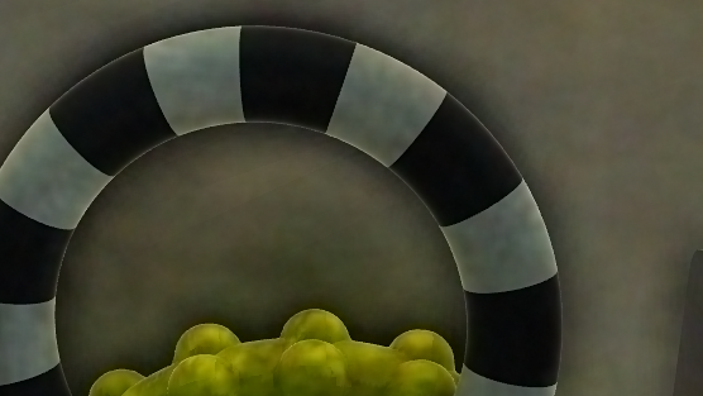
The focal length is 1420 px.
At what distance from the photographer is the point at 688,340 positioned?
138 mm

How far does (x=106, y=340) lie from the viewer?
0.522 ft

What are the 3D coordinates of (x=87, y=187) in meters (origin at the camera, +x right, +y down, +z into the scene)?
(-0.026, -0.001, 0.138)

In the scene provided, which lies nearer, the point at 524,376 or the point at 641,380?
the point at 524,376

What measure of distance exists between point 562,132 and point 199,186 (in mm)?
38

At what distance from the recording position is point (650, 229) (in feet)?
0.50

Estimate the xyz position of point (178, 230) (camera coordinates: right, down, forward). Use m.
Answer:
(-0.019, 0.004, 0.152)

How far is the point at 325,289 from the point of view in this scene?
0.512 feet

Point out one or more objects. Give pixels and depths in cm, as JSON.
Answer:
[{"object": "striped ring", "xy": [249, 85], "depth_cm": 13.4}]

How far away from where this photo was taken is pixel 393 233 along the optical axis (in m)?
0.15

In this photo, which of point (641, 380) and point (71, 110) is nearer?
point (71, 110)

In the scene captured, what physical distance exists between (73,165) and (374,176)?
0.106 feet

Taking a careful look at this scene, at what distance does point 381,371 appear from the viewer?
0.15 m

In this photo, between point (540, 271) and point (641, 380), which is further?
point (641, 380)

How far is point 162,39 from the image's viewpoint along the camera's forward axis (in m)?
0.14

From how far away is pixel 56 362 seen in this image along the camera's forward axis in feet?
0.47

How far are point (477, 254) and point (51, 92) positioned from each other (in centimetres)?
4.7
